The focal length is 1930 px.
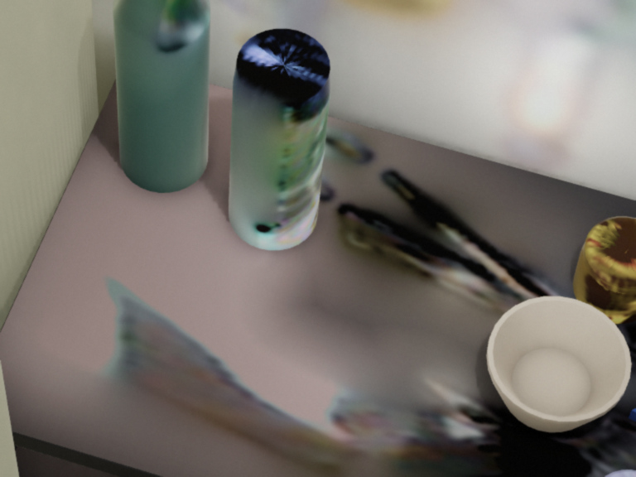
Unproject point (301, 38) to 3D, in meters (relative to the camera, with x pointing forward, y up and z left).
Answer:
(1.408, 0.146, 0.012)

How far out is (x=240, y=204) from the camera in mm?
1501

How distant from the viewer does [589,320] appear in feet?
4.82

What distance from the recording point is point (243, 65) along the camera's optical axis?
54.78 inches

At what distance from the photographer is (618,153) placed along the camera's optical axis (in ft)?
5.09

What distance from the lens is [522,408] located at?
4.642 feet

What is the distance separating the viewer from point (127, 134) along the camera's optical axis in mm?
1514

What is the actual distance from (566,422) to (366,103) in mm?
344

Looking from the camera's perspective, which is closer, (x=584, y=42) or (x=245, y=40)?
(x=584, y=42)

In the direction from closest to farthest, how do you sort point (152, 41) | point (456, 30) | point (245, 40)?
point (152, 41) → point (456, 30) → point (245, 40)

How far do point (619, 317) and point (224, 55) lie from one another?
39.6 centimetres

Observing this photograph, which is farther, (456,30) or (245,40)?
(245,40)

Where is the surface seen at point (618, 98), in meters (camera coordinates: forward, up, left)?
(1.499, 0.108, -0.233)

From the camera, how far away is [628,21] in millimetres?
1426

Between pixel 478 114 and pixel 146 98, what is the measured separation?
0.28 meters

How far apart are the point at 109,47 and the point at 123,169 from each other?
5.75 inches

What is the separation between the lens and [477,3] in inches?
57.60
